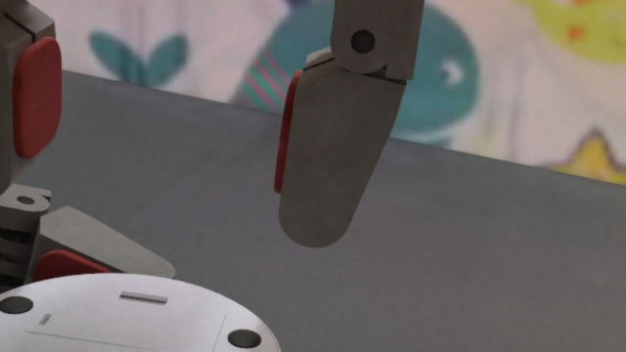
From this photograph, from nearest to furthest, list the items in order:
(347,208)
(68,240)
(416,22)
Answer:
(416,22)
(347,208)
(68,240)

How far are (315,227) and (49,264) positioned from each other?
9.7 centimetres

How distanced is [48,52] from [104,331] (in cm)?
7.9

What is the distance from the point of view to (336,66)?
224 mm

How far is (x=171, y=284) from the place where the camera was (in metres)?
0.269

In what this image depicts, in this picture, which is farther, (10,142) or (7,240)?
(7,240)

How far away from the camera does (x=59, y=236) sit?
0.283 metres

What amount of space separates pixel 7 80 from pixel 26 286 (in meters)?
0.065

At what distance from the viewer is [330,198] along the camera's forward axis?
23.1 cm

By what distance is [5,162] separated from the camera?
23.5cm

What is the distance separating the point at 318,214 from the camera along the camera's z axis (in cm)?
23.3

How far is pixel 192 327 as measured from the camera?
24.5 centimetres

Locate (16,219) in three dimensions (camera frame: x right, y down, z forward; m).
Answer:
(-0.098, 0.014, 0.289)

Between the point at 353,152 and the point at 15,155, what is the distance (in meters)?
0.092

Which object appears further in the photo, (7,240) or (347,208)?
(7,240)

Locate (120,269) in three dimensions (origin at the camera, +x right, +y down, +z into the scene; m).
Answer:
(-0.061, 0.029, 0.276)

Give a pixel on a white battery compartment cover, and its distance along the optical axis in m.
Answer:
[87,313], 0.245 m

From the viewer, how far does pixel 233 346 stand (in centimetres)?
23.9
